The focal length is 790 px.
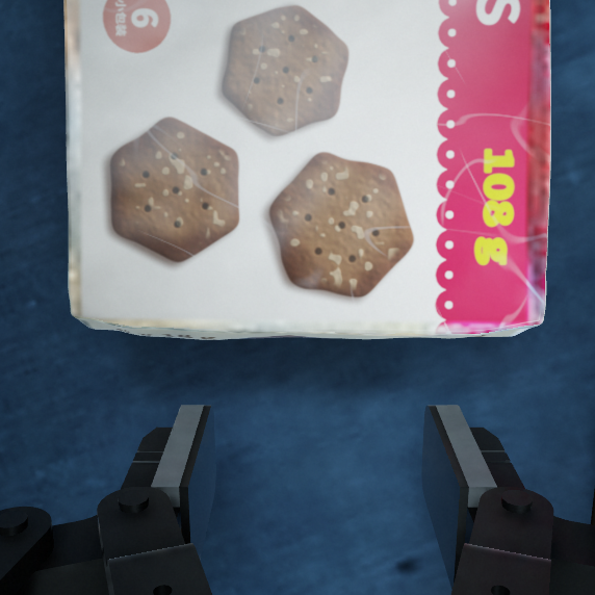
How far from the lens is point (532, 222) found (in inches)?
6.43

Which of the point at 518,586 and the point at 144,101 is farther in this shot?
the point at 144,101

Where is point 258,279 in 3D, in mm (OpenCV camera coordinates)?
(-8, -4, 165)

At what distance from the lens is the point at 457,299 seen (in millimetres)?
164

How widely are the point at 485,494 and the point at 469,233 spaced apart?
5.5cm

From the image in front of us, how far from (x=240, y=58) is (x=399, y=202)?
0.146 feet

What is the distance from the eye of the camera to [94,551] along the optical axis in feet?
0.42

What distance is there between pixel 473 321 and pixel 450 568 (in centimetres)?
4.9

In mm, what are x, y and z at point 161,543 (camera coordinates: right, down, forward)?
(-21, 38, 122)

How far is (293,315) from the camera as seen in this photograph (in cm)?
16.5

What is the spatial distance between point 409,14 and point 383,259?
51mm

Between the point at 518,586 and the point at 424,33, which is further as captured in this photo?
the point at 424,33

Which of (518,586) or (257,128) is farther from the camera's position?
(257,128)

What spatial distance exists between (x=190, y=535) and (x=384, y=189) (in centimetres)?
7.8

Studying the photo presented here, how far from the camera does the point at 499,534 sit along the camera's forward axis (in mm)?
124

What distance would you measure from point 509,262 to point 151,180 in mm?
76

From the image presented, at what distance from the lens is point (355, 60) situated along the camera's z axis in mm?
164

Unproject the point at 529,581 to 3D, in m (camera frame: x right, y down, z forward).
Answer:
(0.031, 0.038, 0.105)

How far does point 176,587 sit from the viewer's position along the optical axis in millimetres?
105

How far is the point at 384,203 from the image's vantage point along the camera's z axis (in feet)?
0.54

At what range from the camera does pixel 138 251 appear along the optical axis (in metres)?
0.17
